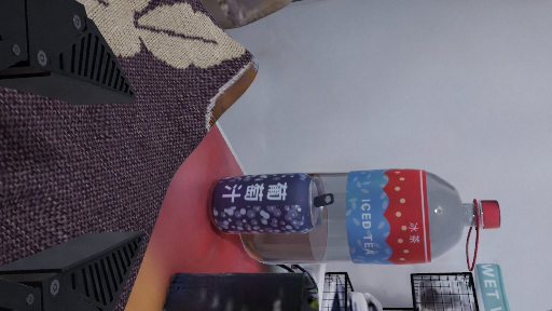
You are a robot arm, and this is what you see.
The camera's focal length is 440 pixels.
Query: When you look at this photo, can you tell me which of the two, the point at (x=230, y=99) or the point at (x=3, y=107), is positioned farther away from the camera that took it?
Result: the point at (x=230, y=99)
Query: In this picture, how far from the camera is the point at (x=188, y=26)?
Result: 39.4cm
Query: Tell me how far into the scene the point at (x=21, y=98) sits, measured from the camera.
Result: 25.2cm
